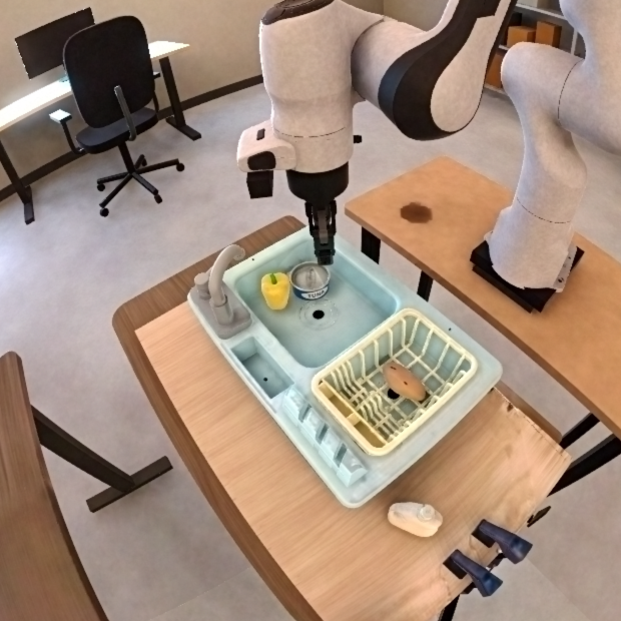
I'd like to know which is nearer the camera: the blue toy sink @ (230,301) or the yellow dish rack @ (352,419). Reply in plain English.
Checking the blue toy sink @ (230,301) against the yellow dish rack @ (352,419), the one with less depth is the yellow dish rack.

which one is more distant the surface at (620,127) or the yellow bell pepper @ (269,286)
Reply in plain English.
Of the surface at (620,127) and the yellow bell pepper @ (269,286), the one with the larger depth is the yellow bell pepper @ (269,286).

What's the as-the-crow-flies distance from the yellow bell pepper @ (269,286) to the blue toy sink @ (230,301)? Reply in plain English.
The 3D distance between the yellow bell pepper @ (269,286) and the blue toy sink @ (230,301) comes to 6.5cm.

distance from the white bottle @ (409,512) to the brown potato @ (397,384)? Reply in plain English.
The distance separating the white bottle @ (409,512) and the brown potato @ (397,384) is roughly 16.5cm.

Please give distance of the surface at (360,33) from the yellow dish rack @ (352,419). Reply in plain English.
Taking depth into account, the surface at (360,33) and the yellow dish rack @ (352,419) are 41.4cm apart.

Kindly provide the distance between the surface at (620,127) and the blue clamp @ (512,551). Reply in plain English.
In the real scene, the surface at (620,127) and the blue clamp @ (512,551) are separated by 51.3cm, point to point.

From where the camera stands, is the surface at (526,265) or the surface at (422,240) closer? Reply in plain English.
Between the surface at (526,265) and the surface at (422,240), the lens is nearest to the surface at (526,265).

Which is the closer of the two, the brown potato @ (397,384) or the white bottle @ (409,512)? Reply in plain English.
In this photo, of the brown potato @ (397,384) and the white bottle @ (409,512), the one closer to the camera is the white bottle.

